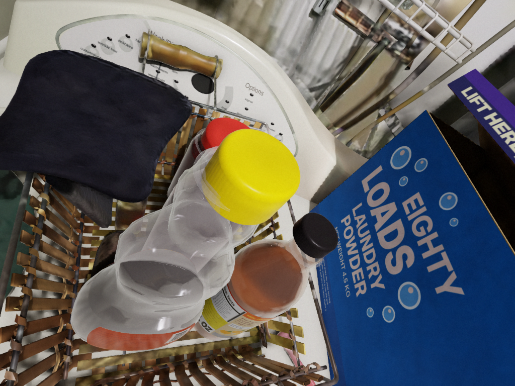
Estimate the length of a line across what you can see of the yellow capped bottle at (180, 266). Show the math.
Physical size: about 6.1 cm
Edge pixels: (129, 226), (216, 294)
Size in pixels = sqrt((216 - 129)^2 + (294 - 226)^2) = 110 px
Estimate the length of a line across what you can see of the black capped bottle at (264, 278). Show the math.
Physical size: about 6.0 cm
Edge pixels: (247, 245), (283, 313)
Size in pixels = sqrt((283 - 247)^2 + (313 - 245)^2) = 77 px
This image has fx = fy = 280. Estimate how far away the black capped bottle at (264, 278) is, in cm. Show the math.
Distance = focal length * physical size / size in pixels = 280 * 6.0 / 77 = 21.8 cm
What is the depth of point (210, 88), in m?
0.402
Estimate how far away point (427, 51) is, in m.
0.710
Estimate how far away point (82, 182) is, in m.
0.227
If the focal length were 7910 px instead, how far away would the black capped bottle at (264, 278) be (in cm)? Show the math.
Distance = focal length * physical size / size in pixels = 7910 * 6.0 / 77 = 616.4 cm
